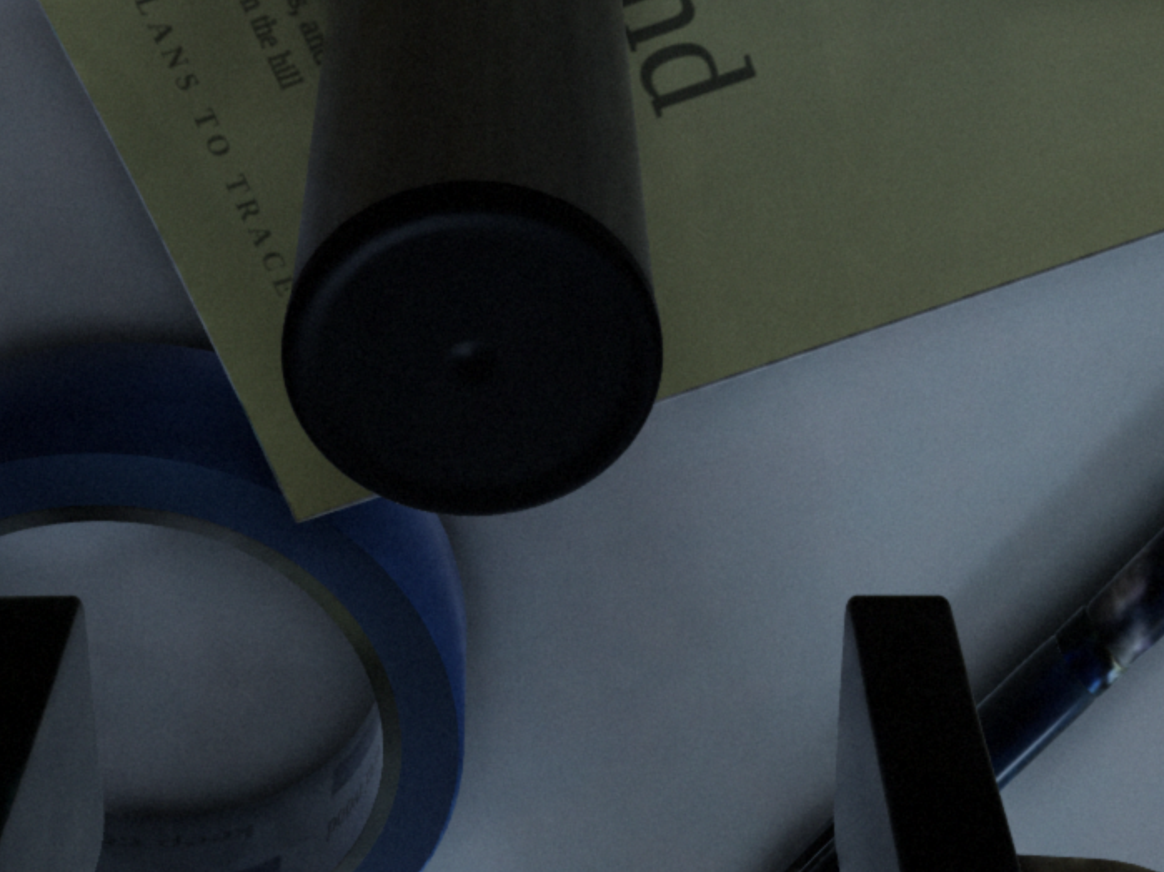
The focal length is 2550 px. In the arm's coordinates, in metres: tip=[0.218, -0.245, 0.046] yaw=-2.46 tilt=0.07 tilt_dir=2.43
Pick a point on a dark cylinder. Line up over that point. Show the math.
Dark cylinder: pixel (443, 320)
Going straight down, the gripper lands at: (473, 447)
Offset right in the picture ≈ -0.002 m
Offset up in the picture ≈ 0.013 m
Picture right, in the arm's axes = (cos(yaw), sin(yaw)) = (cos(-2.46), sin(-2.46)) = (-0.777, -0.630)
Picture up, in the arm's axes = (-sin(yaw), cos(yaw)) = (0.630, -0.777)
Move = offset right × picture right + offset up × picture up = -0.002 × (-0.777, -0.630) + 0.013 × (0.630, -0.777) = (0.010, -0.009) m
Goal = tip + move = (0.218, -0.245) + (0.010, -0.009) = (0.228, -0.254) m
Distance to move = √(0.010² + (-0.009)²) = 0.013 m
Lined up before the move (within 0.02 m)? 0.013 < 0.02, so yes
